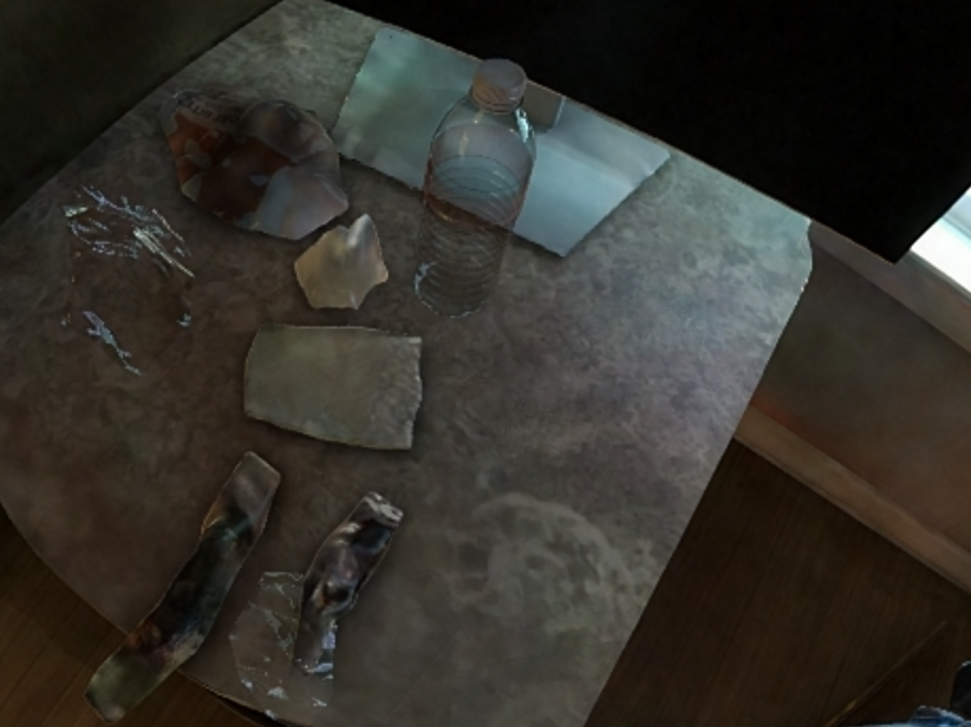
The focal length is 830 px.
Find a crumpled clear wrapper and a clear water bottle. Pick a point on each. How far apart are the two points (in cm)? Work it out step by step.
Crumpled clear wrapper: at (113, 261), depth ≈ 45.0 cm
Clear water bottle: at (456, 240), depth ≈ 49.4 cm
Difference across the image ≈ 21.1 cm
Depth difference = 49.4 - 45.0 = 4.4 cm
Distance = √(difference across the image² + depth difference²) = √(21.1² + 4.4²) = 21.6 cm
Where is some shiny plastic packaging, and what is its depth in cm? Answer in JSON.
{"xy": [285, 670], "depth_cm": 41.8}
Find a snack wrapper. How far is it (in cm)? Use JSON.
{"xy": [223, 151], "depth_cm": 56.6}
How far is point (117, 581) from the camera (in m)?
0.44
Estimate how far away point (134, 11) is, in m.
0.55
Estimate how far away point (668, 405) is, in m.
0.59
